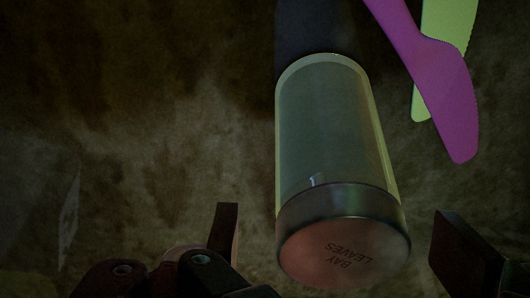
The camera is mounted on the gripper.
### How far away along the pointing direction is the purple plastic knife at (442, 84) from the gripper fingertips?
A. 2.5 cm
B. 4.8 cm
B. 4.8 cm

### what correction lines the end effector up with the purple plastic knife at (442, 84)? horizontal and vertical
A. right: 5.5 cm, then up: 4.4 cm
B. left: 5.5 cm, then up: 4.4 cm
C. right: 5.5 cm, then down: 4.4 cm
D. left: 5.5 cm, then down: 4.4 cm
A. right: 5.5 cm, then up: 4.4 cm

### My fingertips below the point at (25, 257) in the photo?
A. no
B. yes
A. no

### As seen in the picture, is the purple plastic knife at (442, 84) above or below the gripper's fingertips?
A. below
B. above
B. above

